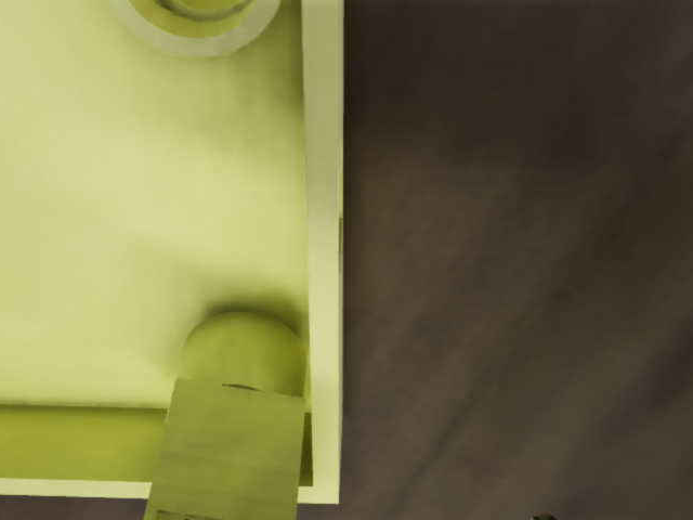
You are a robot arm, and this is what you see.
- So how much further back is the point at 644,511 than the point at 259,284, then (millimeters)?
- Close to 54mm.
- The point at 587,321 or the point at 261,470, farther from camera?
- It would be the point at 587,321.
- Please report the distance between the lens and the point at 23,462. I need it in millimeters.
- Close to 253mm.
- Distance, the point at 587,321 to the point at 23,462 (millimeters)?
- About 147mm.
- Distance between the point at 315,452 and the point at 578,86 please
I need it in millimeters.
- roughly 104mm
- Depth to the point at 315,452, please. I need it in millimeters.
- 239mm or so.
